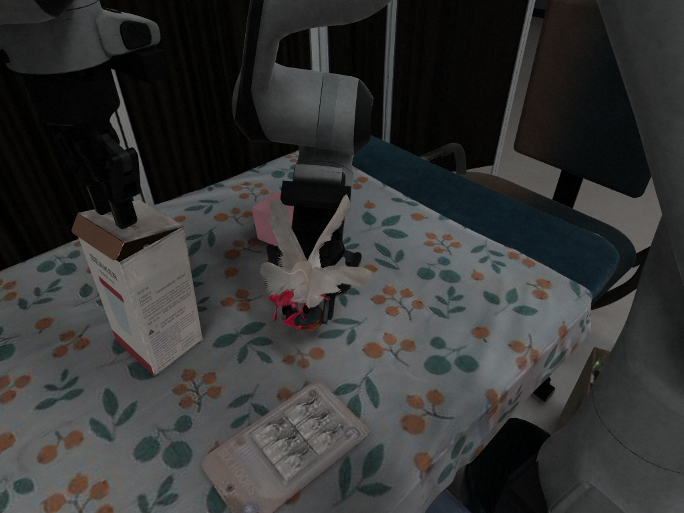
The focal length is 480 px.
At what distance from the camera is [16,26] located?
37.6cm

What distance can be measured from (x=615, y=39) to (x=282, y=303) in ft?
1.53

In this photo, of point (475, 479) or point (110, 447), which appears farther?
point (475, 479)

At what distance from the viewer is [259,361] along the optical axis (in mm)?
653

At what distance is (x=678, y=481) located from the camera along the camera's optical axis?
385 millimetres

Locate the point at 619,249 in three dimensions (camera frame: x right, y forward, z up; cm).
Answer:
(75.4, 129.9, 1.9)

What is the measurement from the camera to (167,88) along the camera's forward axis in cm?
117.1

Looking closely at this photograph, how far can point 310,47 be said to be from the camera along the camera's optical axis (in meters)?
1.24

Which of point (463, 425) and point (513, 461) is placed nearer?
point (463, 425)

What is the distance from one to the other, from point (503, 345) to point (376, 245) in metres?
0.28

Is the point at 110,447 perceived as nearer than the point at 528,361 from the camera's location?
Yes

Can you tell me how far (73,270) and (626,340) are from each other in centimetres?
80.2

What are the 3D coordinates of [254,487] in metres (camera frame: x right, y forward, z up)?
(-0.095, 0.518, -0.250)

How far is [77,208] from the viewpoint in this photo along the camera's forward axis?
1.20 metres

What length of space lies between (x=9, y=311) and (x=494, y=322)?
73.5 centimetres

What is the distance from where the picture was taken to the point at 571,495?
0.45 m

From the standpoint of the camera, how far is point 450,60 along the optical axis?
1.72 meters
